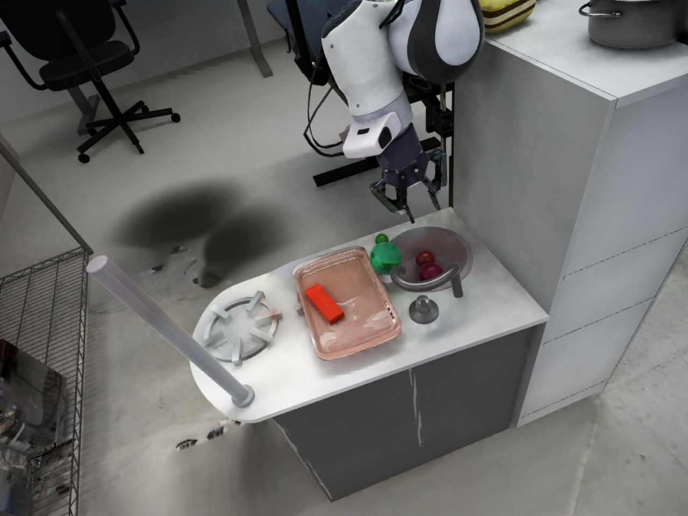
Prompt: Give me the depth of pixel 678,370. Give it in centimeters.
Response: 104.7 cm, roughly.

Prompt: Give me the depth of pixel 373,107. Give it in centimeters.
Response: 60.7 cm, roughly.

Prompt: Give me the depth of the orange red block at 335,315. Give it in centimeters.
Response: 70.0 cm, roughly.

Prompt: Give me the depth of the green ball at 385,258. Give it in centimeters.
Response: 72.1 cm, roughly.

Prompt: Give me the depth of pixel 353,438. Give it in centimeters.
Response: 79.3 cm, roughly.

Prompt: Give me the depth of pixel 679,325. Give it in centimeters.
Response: 112.9 cm, roughly.

